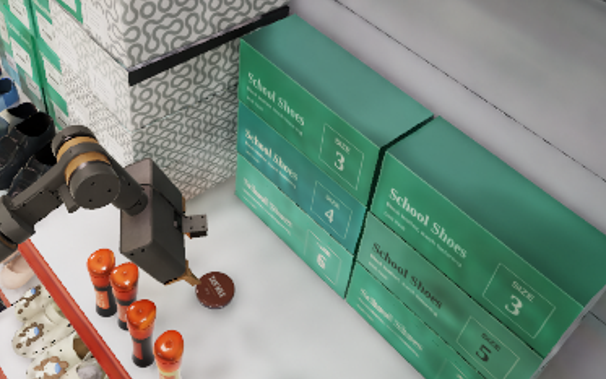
**Estimate how far from the lens the green shoe box at 462,326 is.**
978 mm

**Estimate how far the spot at pixel 121,176 lies from the green shoe box at 462,326 in the physical scene.**
510 mm

**How far from the camera would you say the spot at pixel 353,373 is?**
1106 mm

**Tell me how far into the scene the spot at pixel 314,319 sits, measured from the camera.**
1160 mm

**How big is the depth gap between the spot at pixel 142,347 and the spot at pixel 520,321?**
139 mm

**the spot at pixel 121,176 further from lens than the spot at pixel 215,179**
nope

